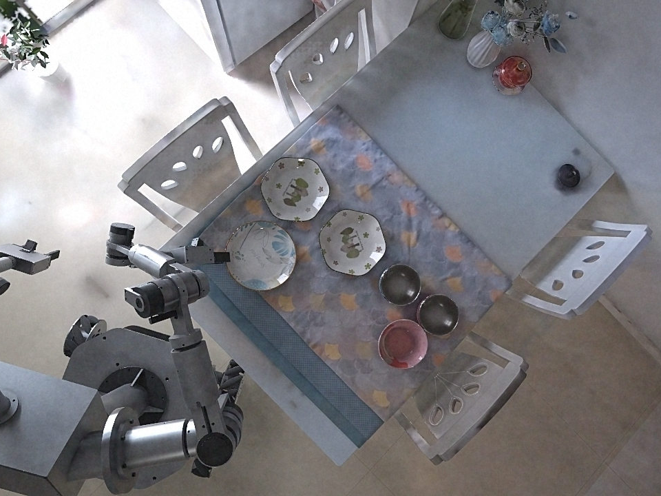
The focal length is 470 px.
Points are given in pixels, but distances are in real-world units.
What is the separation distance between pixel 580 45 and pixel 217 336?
1325 millimetres

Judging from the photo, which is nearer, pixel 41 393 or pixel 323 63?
pixel 41 393

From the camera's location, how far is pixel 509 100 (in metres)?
1.523

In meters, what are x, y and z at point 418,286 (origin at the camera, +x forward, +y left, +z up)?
(1.385, -0.263, -0.116)

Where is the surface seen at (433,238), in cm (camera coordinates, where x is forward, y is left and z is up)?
(145.6, -32.4, 3.1)

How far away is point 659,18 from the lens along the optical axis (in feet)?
3.465

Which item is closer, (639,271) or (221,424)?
(221,424)

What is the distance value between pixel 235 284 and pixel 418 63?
3.014 ft

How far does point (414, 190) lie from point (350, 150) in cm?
23.9

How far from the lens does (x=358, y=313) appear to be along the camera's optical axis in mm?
1413

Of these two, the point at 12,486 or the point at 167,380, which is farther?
the point at 167,380

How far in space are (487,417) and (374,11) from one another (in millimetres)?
1349

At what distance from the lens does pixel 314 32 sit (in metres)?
1.319

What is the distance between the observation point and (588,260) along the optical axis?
144.4 cm

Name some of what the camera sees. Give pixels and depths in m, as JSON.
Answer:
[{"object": "white chair", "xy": [575, 253], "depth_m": 1.498}, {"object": "green glass vase", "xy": [451, 25], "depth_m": 1.470}]

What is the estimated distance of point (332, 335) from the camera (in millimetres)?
1401

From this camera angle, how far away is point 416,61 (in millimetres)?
1515

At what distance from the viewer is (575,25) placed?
1.243 meters
